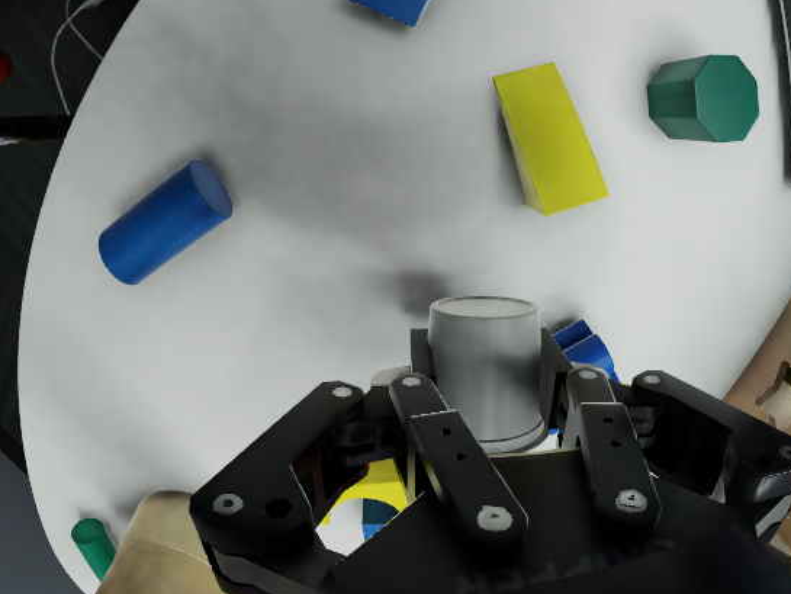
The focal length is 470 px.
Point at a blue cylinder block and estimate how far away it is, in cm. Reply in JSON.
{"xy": [199, 186], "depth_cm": 16.9}
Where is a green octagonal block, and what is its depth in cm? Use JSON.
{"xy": [693, 109], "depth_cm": 16.9}
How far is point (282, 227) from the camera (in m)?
0.201
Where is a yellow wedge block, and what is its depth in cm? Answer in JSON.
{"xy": [539, 129], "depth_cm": 19.0}
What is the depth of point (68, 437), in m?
0.214
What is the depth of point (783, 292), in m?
0.236
